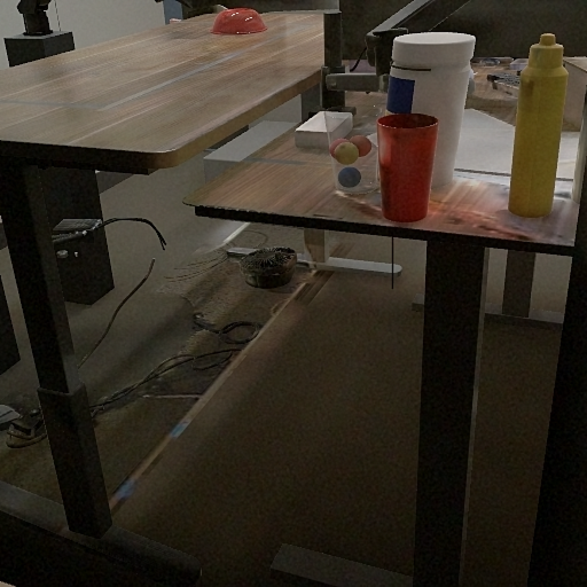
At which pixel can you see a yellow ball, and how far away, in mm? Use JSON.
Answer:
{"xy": [349, 153], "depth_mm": 1030}

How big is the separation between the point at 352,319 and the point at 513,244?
4.811 ft

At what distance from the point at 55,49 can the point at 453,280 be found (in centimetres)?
163.9

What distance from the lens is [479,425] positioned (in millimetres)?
1895

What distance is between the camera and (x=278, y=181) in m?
1.158

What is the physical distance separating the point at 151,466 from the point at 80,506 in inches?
11.71

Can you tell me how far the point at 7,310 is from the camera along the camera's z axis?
2.184 metres

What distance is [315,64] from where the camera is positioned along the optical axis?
1.624 m

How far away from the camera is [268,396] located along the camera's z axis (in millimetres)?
2048

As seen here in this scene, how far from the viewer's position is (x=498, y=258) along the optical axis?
2768 millimetres

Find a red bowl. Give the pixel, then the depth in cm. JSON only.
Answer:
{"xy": [244, 22], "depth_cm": 206.6}

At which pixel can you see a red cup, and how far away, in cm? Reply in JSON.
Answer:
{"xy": [399, 145], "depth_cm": 93.5}

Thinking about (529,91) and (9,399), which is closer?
(529,91)

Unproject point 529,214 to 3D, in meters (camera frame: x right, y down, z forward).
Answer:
(0.304, -0.101, 0.978)

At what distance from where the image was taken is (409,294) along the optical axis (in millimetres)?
2546

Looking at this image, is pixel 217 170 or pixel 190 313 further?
pixel 217 170

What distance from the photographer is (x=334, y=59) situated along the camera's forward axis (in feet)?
4.732

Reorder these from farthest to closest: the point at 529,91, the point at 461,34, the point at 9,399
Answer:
the point at 9,399 > the point at 461,34 > the point at 529,91

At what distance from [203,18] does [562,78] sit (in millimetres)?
1738

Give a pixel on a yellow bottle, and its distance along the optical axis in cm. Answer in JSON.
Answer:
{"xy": [531, 153], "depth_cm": 94.4}

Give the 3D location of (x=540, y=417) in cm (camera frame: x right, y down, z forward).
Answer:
(62.3, 31.4, 191.4)
